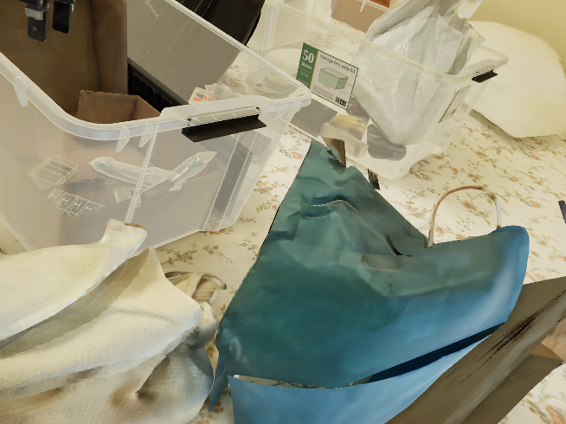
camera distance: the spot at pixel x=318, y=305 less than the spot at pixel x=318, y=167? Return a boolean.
True

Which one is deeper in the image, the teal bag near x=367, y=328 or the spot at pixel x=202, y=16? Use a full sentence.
Of the spot at pixel x=202, y=16 and the teal bag near x=367, y=328, the more remote from the camera is the spot at pixel x=202, y=16.

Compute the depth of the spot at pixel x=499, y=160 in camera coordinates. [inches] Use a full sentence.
The spot at pixel x=499, y=160 sits 56.7 inches from the camera.

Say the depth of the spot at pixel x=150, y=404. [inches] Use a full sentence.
The z-distance from the camera to the spot at pixel x=150, y=404 is 18.9 inches.

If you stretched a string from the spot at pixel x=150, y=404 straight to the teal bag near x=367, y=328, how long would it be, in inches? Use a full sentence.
The teal bag near x=367, y=328 lies at a distance from the spot at pixel x=150, y=404 of about 9.6 inches.

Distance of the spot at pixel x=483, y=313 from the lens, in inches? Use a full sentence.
In camera coordinates, the spot at pixel x=483, y=313 has a depth of 15.4 inches.

